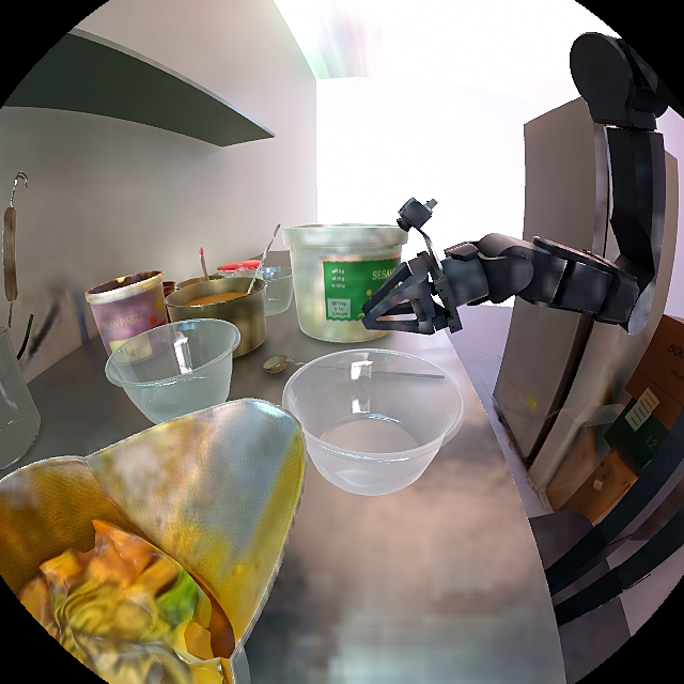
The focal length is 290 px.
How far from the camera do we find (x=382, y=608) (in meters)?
0.121

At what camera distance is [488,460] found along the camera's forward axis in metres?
0.230

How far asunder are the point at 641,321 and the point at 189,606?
65.3cm

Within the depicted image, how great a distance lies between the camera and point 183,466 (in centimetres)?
14.8

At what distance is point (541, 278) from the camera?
26.1 cm

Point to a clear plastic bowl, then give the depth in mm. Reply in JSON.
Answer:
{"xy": [375, 439], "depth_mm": 266}

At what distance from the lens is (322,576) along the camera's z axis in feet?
0.471

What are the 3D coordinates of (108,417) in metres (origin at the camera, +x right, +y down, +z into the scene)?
(-0.302, 0.097, 0.273)

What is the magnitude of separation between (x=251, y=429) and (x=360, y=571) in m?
0.121

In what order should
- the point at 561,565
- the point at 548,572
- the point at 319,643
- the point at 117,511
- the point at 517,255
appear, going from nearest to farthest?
the point at 319,643, the point at 117,511, the point at 517,255, the point at 561,565, the point at 548,572

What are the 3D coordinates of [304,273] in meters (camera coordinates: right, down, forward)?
(-0.059, -0.107, 0.431)

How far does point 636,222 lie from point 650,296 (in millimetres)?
140

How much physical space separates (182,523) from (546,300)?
40.7 centimetres

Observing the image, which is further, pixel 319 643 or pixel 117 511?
pixel 117 511

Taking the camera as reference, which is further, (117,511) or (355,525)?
(355,525)

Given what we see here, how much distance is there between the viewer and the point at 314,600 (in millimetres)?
127

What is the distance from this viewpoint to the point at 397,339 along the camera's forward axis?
479mm

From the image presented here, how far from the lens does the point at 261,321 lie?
44.7cm
